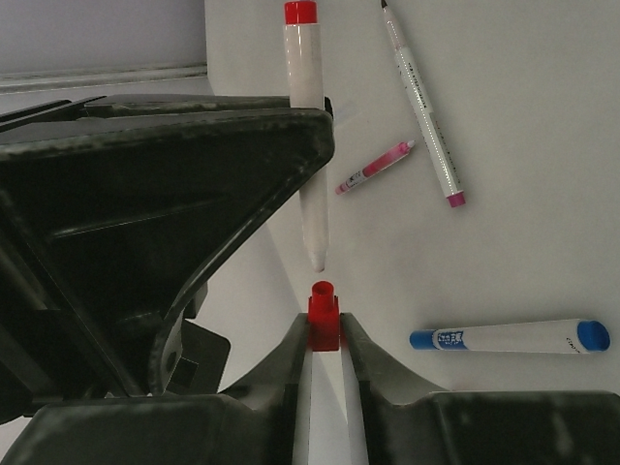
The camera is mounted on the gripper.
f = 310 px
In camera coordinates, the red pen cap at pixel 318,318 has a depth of 5 in.
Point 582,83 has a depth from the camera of 5 in.
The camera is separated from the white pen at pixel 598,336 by 5 in.
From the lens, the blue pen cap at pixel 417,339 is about 10 in away.
